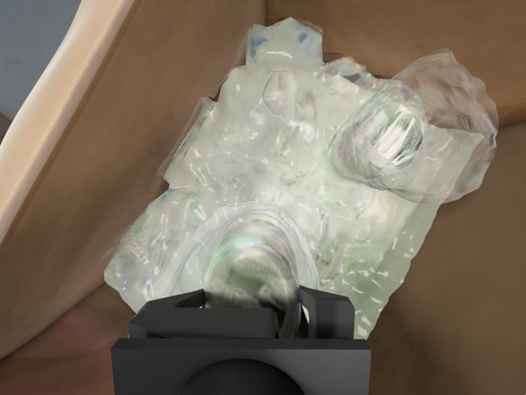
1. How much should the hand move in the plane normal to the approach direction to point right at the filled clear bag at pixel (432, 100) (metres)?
0.229m to the right, 0.190m up
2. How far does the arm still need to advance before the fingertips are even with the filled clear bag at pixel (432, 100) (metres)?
0.137m
